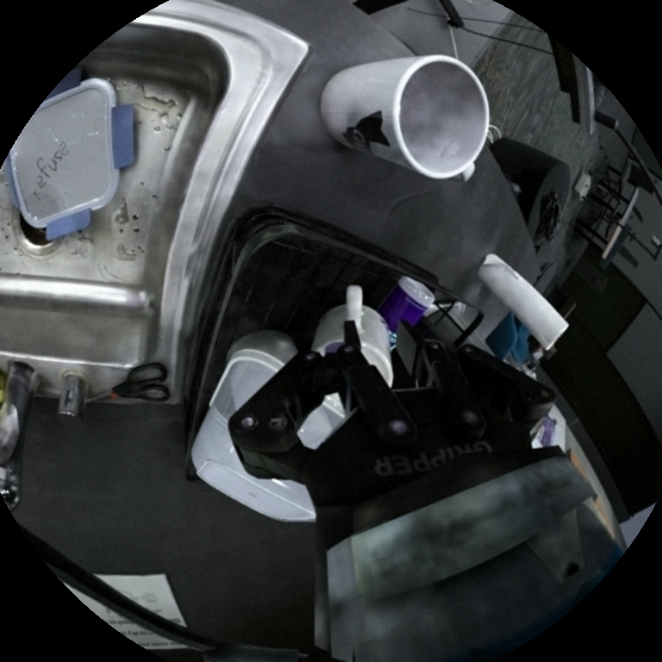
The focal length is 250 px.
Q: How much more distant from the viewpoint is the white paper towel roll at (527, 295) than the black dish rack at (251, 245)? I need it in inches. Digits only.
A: 9.8
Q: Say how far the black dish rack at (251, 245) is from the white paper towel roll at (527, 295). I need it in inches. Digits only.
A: 18.1
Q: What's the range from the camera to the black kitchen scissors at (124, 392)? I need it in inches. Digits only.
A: 10.7
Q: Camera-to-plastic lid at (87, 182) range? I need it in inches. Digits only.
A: 6.5
